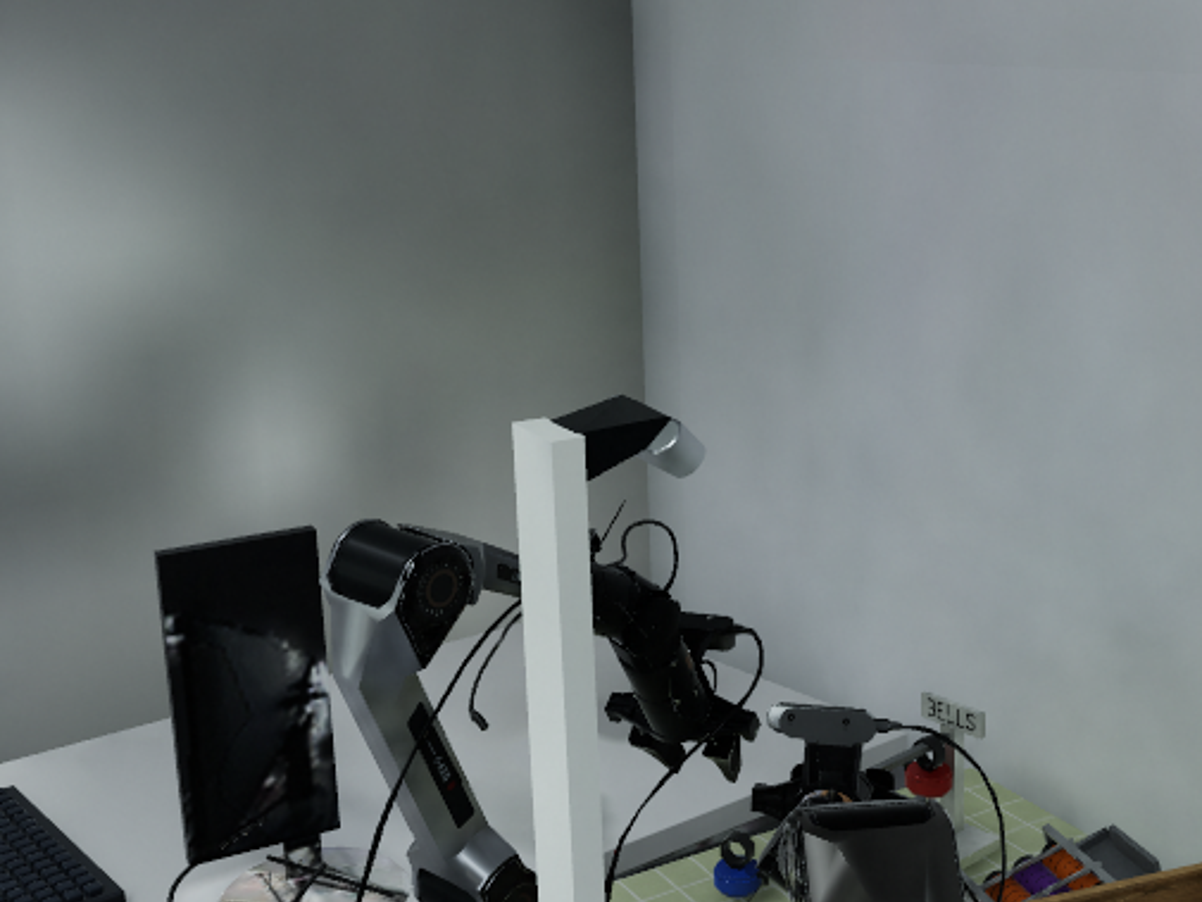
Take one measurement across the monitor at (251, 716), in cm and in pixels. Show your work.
Actual size ≈ 14.3 cm
Edges: (171, 730), (330, 704)
Apparent size = √((330 − 171)² + (730 − 704)²) = 161 px
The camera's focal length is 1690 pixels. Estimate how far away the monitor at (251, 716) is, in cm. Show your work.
Distance from the camera = focal length × actual size / apparent size = 1690 × 14.3 / 161 = 150.1 cm
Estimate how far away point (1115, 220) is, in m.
1.538
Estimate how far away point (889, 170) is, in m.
1.815
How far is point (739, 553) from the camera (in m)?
2.201
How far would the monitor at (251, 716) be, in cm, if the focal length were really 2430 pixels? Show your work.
Distance from the camera = focal length × actual size / apparent size = 2430 × 14.3 / 161 = 215.8 cm
